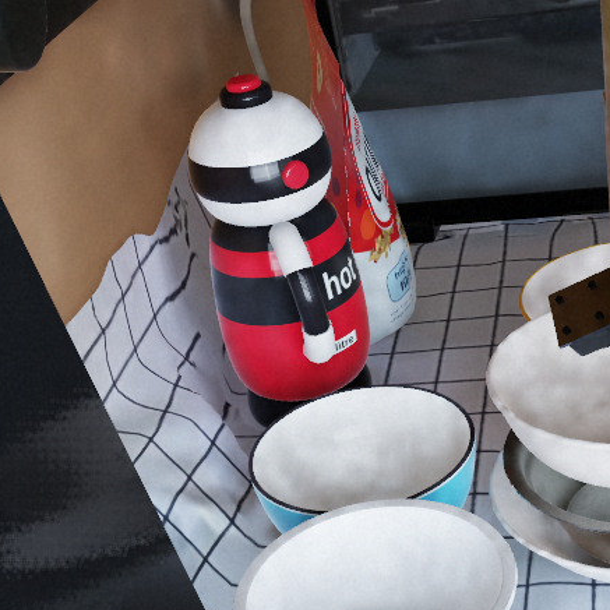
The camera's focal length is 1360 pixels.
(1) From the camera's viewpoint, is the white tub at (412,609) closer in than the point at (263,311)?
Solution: Yep
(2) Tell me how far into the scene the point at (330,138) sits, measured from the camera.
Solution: 986 mm
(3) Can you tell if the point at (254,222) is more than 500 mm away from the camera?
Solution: Yep
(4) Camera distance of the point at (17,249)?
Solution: 540 mm
